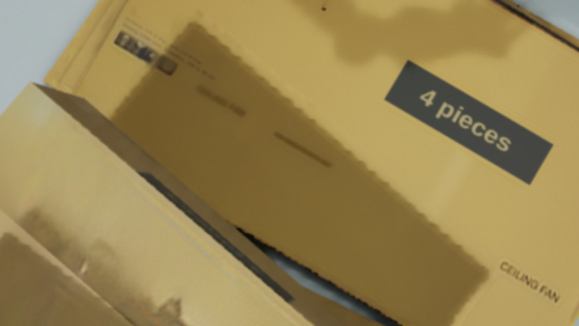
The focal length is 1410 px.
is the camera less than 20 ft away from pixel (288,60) Yep
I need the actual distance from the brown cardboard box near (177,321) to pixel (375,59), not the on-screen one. Roughly 1.9 ft
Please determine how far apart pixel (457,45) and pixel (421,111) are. Roughly 0.4 ft
